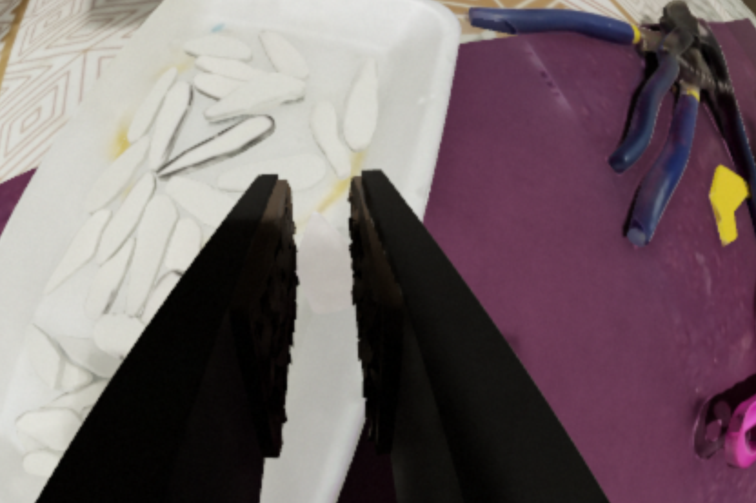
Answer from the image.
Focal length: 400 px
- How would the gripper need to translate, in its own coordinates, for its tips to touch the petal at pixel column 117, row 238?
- left by 8.1 cm, down by 2.7 cm and forward by 5.6 cm
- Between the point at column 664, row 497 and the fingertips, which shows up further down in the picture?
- the point at column 664, row 497
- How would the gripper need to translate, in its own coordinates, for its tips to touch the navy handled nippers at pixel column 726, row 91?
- right by 26.8 cm, up by 5.0 cm and forward by 10.4 cm
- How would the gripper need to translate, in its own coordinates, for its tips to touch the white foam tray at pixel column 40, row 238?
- left by 11.7 cm, down by 2.6 cm and forward by 5.0 cm
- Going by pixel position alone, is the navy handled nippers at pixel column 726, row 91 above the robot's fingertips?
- yes
